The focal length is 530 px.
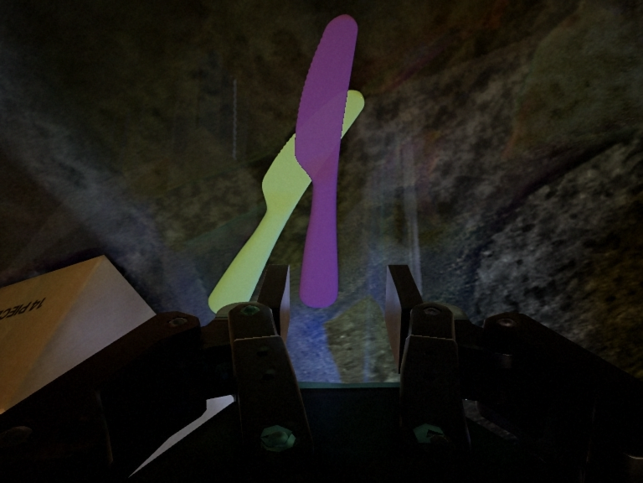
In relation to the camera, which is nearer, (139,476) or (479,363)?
(139,476)

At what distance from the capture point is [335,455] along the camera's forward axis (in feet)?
0.308

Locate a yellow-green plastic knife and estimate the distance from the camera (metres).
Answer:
(285, 194), 0.279 metres

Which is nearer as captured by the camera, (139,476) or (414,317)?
(139,476)

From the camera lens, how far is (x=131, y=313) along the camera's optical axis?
0.325m

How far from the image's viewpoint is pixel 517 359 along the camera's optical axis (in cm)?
13.3

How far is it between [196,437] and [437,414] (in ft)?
0.146

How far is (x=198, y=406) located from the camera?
0.140 m

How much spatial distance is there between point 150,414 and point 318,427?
56 millimetres

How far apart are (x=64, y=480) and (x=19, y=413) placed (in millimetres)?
18

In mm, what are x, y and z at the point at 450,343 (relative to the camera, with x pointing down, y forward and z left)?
(22, 117, -28)

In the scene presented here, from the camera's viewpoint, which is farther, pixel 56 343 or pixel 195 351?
pixel 56 343

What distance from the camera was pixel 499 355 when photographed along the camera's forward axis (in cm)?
13.3

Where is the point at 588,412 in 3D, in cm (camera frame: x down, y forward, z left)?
(3.6, 11.0, -5.6)

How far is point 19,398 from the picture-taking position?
24.4cm

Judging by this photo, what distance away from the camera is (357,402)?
10.9cm

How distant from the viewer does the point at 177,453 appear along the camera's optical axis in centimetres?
9.5

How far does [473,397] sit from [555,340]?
0.027 metres
